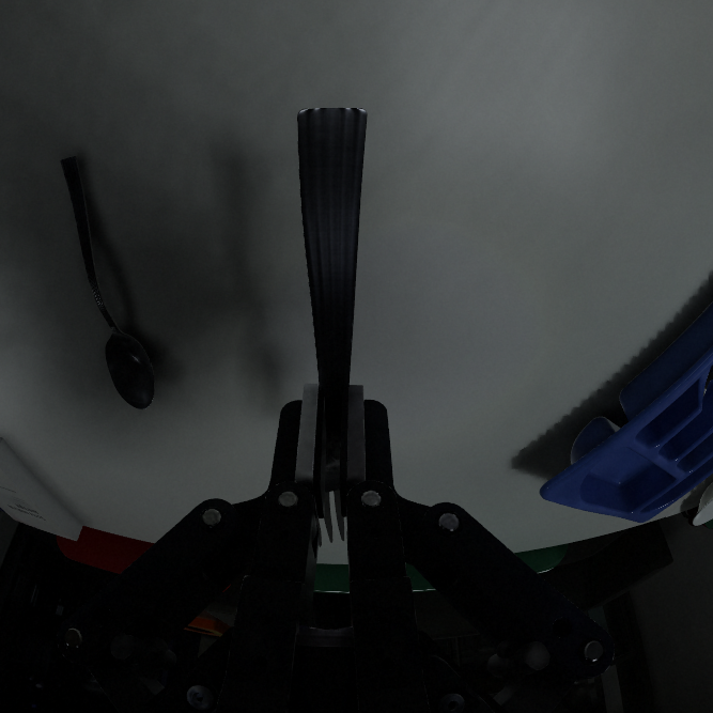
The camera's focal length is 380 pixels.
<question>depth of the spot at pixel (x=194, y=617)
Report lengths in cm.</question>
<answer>8.0 cm</answer>
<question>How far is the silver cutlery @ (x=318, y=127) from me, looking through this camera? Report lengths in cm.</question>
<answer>7.1 cm</answer>
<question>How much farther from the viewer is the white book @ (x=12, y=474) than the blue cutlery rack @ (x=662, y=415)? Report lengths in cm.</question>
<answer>9.0 cm</answer>
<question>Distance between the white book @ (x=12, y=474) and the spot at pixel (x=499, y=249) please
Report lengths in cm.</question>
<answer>61.6 cm</answer>
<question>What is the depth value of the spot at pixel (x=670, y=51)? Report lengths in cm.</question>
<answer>11.0 cm</answer>
